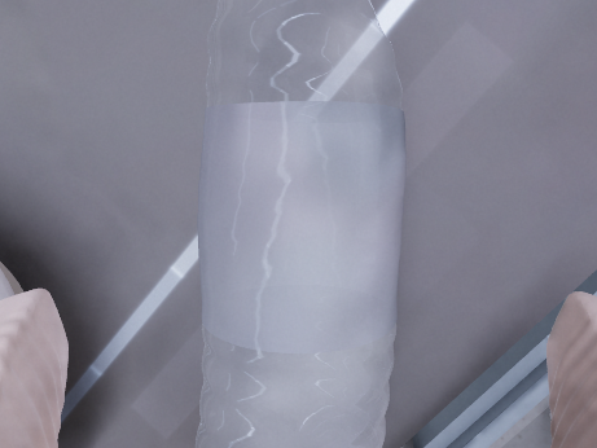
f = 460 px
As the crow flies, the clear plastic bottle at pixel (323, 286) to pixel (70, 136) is 5.5 inches.
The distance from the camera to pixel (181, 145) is 7.4 inches.
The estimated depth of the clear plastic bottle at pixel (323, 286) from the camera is 4.9 inches.
